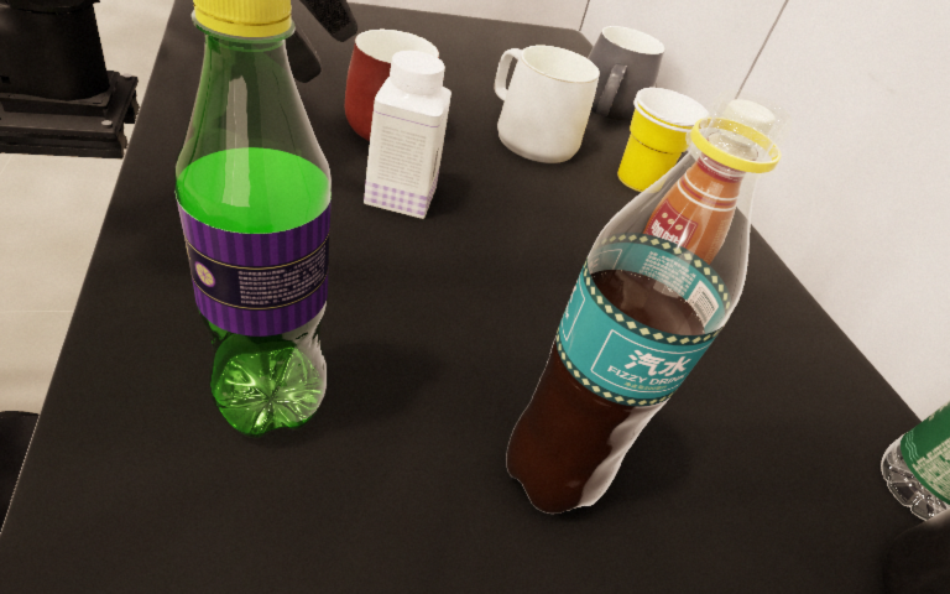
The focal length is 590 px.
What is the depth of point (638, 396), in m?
0.252
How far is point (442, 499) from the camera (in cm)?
33.3
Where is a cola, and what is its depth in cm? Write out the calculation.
Location: (643, 339)
Edges: (586, 259), (711, 342)
Size in the image = sqrt((711 - 586)**2 + (342 - 259)**2) = 150 px
Actual size ~ 5.9 cm
Distance = focal length * actual size / size in the image = 590 * 5.9 / 150 = 23.2 cm
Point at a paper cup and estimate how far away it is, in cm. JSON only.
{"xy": [659, 104], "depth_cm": 61.4}
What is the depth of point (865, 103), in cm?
49.6
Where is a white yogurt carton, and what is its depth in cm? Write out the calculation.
Location: (418, 89)
Edges: (394, 211), (420, 52)
Size in the image = sqrt((420 - 394)**2 + (211 - 52)**2) = 161 px
Actual size ~ 13.1 cm
Distance = focal length * actual size / size in the image = 590 * 13.1 / 161 = 48.0 cm
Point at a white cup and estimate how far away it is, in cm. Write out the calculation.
Location: (560, 76)
Edges: (527, 158), (554, 47)
Size in the image = sqrt((554 - 527)**2 + (158 - 47)**2) = 114 px
Actual size ~ 12.3 cm
Distance = focal length * actual size / size in the image = 590 * 12.3 / 114 = 63.7 cm
